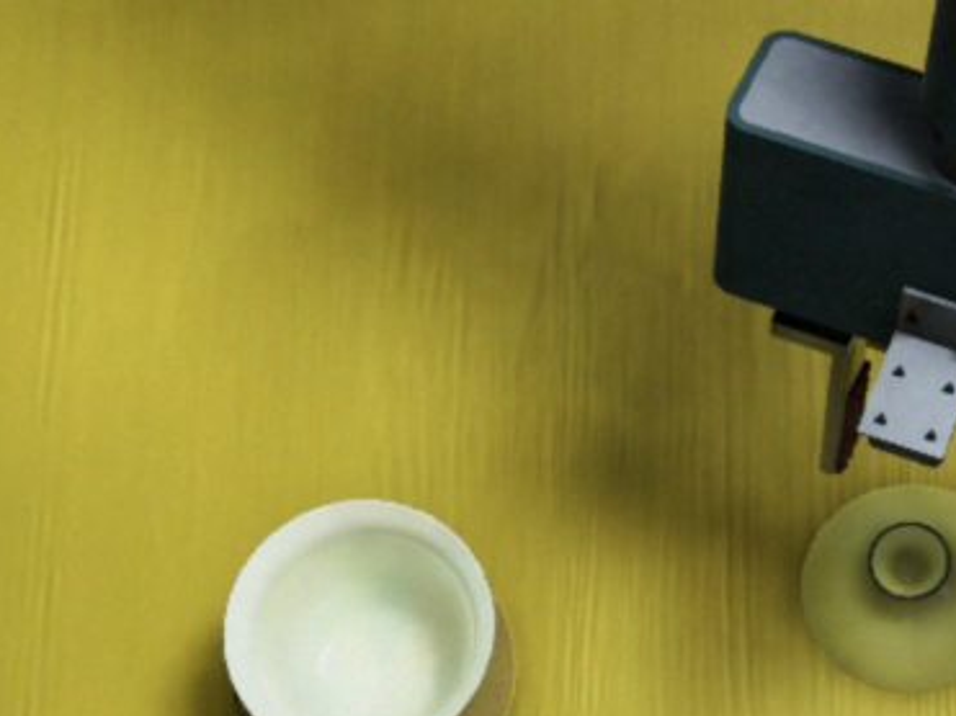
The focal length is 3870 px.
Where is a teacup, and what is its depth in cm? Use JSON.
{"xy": [331, 660], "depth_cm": 131.7}
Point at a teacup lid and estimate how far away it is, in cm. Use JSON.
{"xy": [895, 560], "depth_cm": 130.2}
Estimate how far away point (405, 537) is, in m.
1.288
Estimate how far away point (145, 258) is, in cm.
138.4
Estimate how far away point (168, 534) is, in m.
1.350
